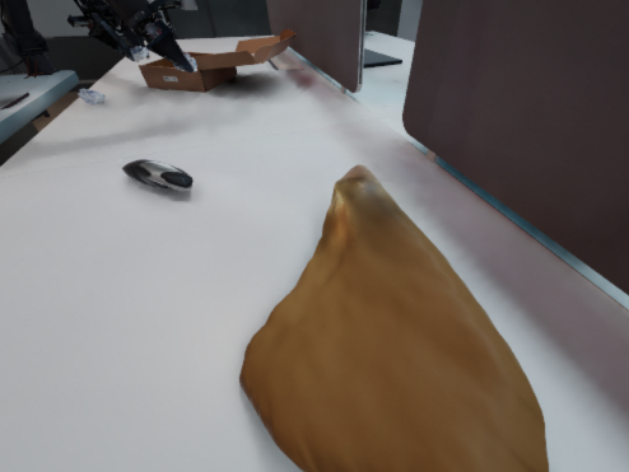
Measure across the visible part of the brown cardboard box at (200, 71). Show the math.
Real span ≈ 40.2 cm
Opposite edges: (147, 84), (281, 52)
Apparent span = sqrt((281 - 147)^2 + (84 - 52)^2) = 138 px
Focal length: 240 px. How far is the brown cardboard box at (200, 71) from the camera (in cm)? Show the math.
Distance = focal length * real span / apparent span = 240 * 40.2 / 138 = 69.9 cm
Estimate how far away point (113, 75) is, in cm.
83.0
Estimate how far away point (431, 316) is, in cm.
15.3
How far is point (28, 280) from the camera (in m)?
0.26
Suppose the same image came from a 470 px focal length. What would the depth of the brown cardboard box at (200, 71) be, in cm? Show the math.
Distance = focal length * real span / apparent span = 470 * 40.2 / 138 = 136.9 cm
